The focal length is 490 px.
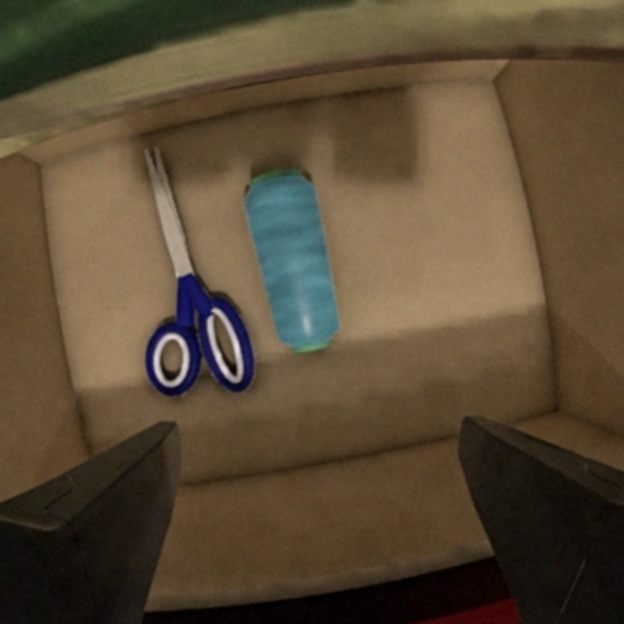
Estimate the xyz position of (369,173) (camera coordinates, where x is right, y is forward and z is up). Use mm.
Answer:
(44, 362, 105)

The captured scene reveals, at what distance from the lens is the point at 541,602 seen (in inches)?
2.79

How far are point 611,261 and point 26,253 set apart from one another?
1.300 ft

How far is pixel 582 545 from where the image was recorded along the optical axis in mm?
63

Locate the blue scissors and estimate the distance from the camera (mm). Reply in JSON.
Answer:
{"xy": [187, 297], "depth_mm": 343}

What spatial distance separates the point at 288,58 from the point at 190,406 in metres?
0.298

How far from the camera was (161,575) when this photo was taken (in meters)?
0.211

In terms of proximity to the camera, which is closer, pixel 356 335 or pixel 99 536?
pixel 99 536

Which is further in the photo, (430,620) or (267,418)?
(267,418)

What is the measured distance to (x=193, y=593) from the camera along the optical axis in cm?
19.3

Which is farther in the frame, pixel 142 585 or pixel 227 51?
pixel 227 51

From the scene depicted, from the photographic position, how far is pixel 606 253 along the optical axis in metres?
0.271

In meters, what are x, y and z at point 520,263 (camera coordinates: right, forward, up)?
(0.165, 0.366, 0.040)

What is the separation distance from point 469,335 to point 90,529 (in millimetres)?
341

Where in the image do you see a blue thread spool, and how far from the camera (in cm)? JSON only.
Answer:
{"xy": [290, 208], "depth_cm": 31.0}

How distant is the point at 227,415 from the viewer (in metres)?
0.358

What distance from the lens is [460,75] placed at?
0.353 m

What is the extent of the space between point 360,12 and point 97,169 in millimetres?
320

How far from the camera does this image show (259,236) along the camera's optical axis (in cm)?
31.8
